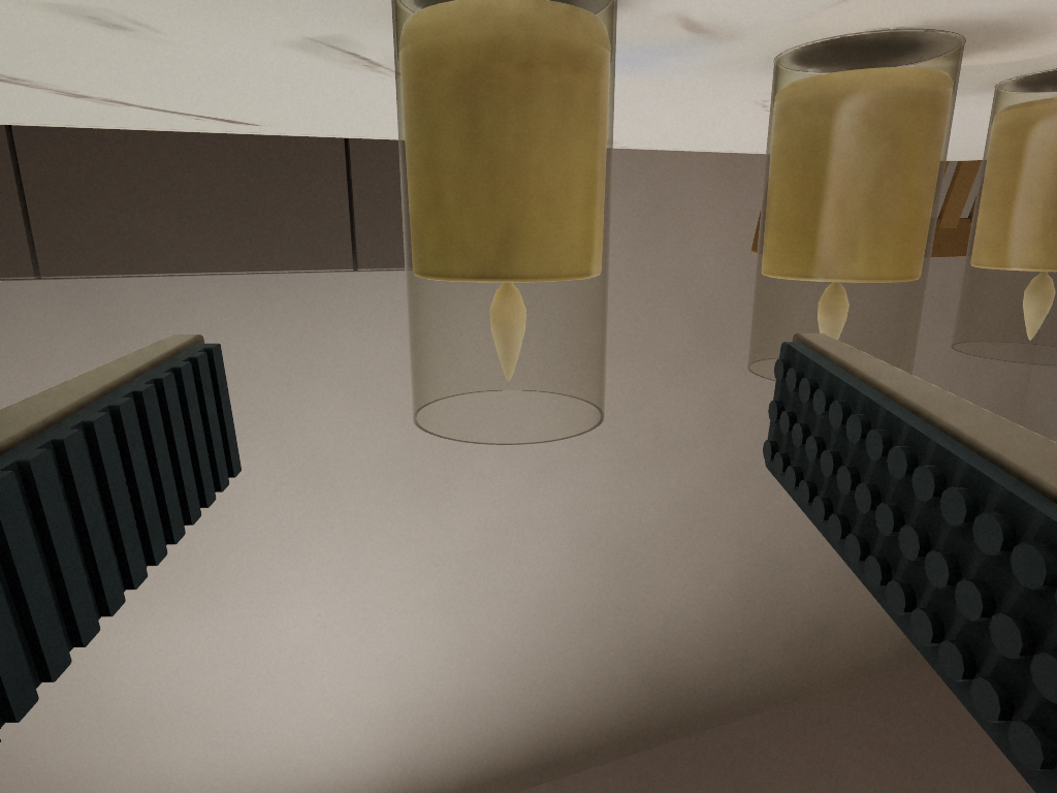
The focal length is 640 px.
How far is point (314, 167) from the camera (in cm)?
90.8
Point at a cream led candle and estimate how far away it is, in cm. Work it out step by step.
Position in the image: (475, 259)
Edge pixels: (402, 222), (610, 222)
Span in pixels = 610 - 402 = 208 px
Real span ≈ 4.8 cm
Distance from the camera = focal length × real span / span in pixels = 640 × 4.8 / 208 = 14.8 cm
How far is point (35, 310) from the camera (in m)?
1.208
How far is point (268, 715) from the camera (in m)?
1.576
